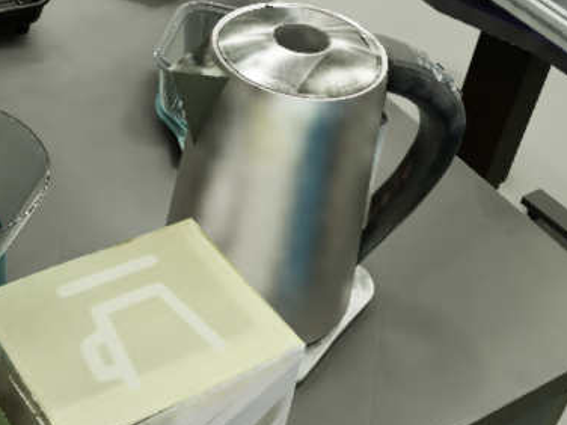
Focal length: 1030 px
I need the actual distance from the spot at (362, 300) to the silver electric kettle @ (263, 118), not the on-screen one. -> It's about 23.9cm.
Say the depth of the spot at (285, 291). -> Approximately 72.4cm.
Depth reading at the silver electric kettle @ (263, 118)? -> Somewhere near 64.4cm.
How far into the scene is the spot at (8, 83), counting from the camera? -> Around 99.6cm.
